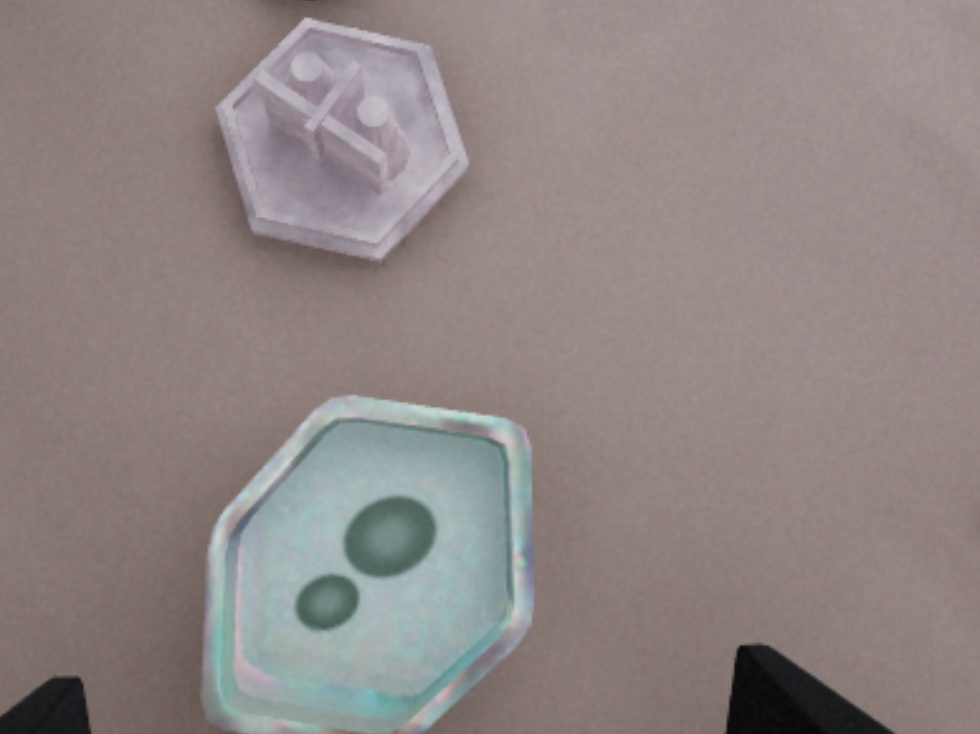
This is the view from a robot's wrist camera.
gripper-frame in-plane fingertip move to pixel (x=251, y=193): Left by 2.6 centimetres, then up by 2.5 centimetres.
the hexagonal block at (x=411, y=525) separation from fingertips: 3.2 centimetres.
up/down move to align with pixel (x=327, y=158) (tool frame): Up by 3.0 centimetres.
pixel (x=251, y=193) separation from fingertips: 10.0 centimetres.
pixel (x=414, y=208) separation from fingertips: 9.7 centimetres.
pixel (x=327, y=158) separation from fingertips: 10.2 centimetres.
